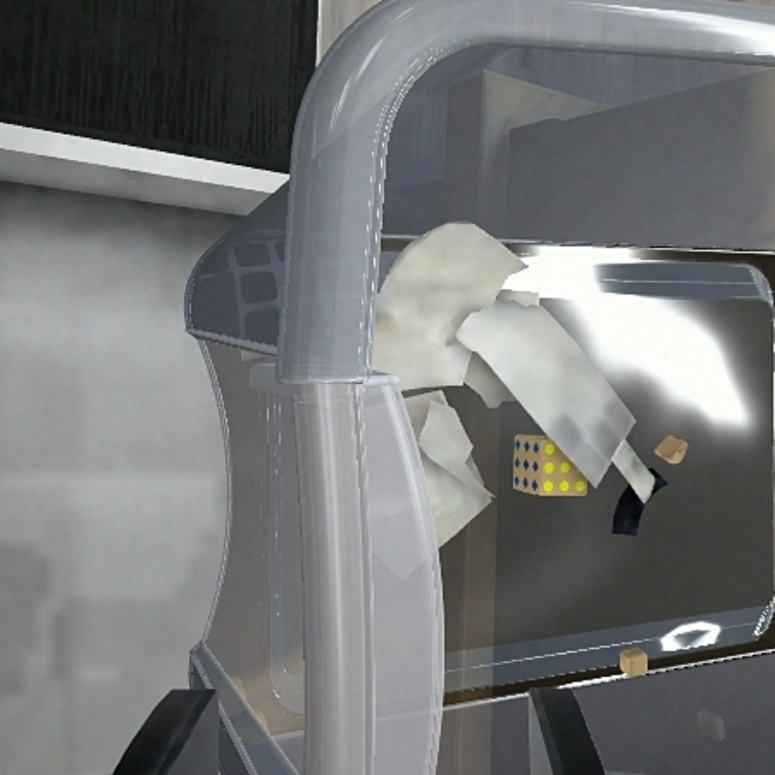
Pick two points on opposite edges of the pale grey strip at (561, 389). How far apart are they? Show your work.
Physical span ~ 13.0 cm
Endpoints: (484, 305), (652, 488)
Span in pixels = sqrt((652 - 484)**2 + (488 - 305)**2) = 248 px
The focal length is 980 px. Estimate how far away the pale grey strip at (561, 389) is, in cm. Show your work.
Distance from the camera = focal length * physical span / span in pixels = 980 * 13.0 / 248 = 51.4 cm
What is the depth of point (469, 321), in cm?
49.5
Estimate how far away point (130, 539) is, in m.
0.595
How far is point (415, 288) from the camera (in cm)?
48.6
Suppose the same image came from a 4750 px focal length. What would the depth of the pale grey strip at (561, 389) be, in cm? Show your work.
Distance from the camera = focal length * physical span / span in pixels = 4750 * 13.0 / 248 = 249.0 cm
